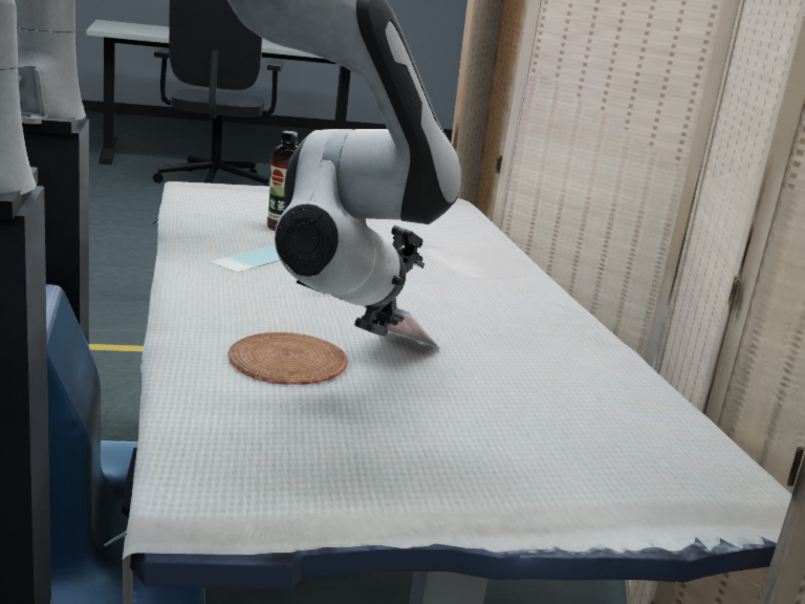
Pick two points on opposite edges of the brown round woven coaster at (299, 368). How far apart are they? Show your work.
True span ~ 15.9 cm
Edges: (228, 358), (347, 358)
Span in the image = 347 - 228 = 119 px
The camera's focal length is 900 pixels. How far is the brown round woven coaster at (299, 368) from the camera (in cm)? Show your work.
Distance from the camera = focal length * true span / span in the image = 900 * 15.9 / 119 = 120.3 cm
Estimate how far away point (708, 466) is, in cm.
107.1
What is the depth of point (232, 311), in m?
1.35
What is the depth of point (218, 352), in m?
1.21
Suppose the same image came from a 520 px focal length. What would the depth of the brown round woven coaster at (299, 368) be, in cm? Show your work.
Distance from the camera = focal length * true span / span in the image = 520 * 15.9 / 119 = 69.5 cm
